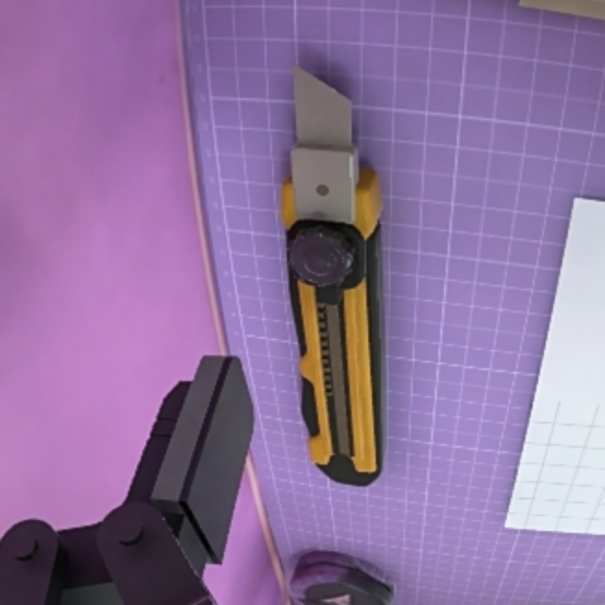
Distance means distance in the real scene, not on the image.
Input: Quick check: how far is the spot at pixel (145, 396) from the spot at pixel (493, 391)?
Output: 13.2 cm
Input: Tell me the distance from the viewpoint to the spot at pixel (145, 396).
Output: 20.1 cm
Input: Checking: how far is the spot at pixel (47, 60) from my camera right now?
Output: 12.7 cm
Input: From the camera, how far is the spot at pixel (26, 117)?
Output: 12.6 cm
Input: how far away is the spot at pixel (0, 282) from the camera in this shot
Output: 13.0 cm
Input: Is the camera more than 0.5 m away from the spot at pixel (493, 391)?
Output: Nope
